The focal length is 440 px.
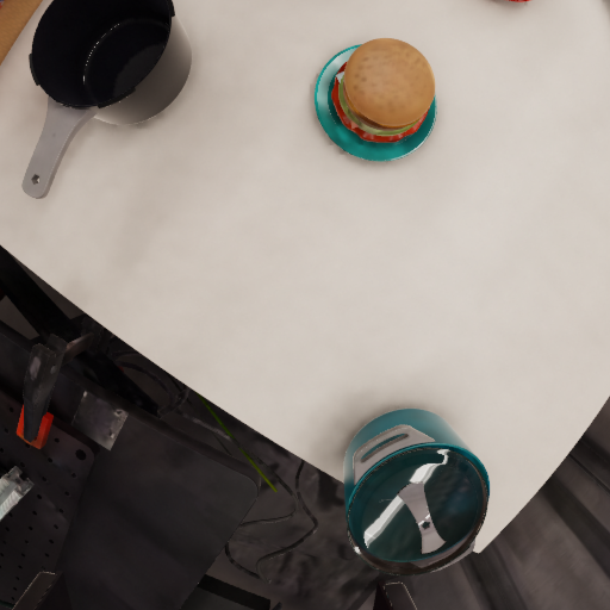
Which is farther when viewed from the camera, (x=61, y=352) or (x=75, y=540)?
(x=75, y=540)

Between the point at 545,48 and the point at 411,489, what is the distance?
1.294 ft

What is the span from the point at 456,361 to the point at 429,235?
11.1 cm

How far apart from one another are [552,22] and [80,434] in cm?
57.5

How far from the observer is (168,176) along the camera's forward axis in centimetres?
34.1

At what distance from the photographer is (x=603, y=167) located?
342 millimetres

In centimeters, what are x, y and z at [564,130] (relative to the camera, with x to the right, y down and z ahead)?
(24.1, -15.2, 33.6)

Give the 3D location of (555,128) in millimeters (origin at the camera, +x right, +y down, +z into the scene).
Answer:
(232, -154, 336)

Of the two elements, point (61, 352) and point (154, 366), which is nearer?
point (61, 352)

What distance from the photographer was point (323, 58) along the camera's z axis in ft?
1.068

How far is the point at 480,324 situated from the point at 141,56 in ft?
1.227

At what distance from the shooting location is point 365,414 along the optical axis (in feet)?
1.239

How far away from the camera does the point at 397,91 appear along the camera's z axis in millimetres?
269

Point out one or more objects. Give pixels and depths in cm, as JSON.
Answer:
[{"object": "toy hamburger", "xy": [365, 85], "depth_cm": 27.0}, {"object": "black pot", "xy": [131, 43], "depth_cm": 31.7}]

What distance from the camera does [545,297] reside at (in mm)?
362

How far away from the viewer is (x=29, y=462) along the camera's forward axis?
1.089ft

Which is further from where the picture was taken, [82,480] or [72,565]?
[72,565]

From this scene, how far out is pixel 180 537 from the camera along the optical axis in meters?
0.357
